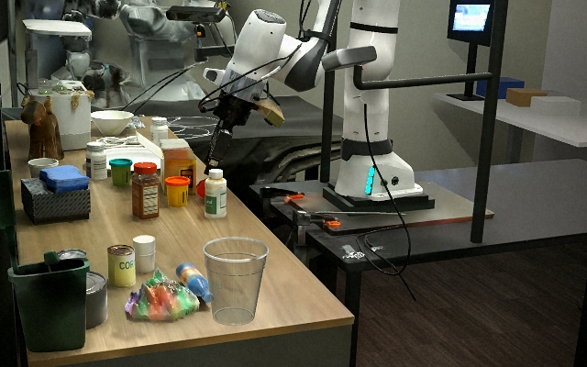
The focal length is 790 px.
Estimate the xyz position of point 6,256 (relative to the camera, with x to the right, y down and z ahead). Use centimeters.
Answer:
(-44.4, 11.3, 123.1)

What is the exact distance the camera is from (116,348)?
1049mm

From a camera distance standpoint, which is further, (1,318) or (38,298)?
(1,318)

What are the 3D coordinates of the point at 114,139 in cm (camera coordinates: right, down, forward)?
(-48.0, -11.9, 212.8)

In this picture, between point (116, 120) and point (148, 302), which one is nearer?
point (148, 302)

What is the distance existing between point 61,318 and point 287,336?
31.6 centimetres

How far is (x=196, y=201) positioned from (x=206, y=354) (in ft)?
2.031

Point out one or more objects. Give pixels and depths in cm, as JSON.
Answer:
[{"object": "blue kitchen sponge", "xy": [65, 181], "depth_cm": 149.3}, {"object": "dark green container", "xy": [48, 315], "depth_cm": 101.6}, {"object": "brown toy moose", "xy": [36, 116], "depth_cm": 178.5}, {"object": "clear plastic cup", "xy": [234, 303], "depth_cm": 110.8}, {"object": "white planter machine", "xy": [56, 24], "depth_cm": 207.4}]

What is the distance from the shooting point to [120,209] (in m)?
1.608

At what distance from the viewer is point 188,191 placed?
1.715 m

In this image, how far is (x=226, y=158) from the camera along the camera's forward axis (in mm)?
2696

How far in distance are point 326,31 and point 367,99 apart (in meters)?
0.309

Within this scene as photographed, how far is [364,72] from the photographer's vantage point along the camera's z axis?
1818 millimetres

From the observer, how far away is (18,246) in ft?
4.561

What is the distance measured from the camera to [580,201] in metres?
2.162

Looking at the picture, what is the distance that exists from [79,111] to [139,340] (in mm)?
1085

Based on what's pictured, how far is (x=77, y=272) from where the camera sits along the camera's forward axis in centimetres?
101.2

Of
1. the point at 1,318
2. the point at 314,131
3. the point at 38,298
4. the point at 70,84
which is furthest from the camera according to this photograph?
the point at 314,131
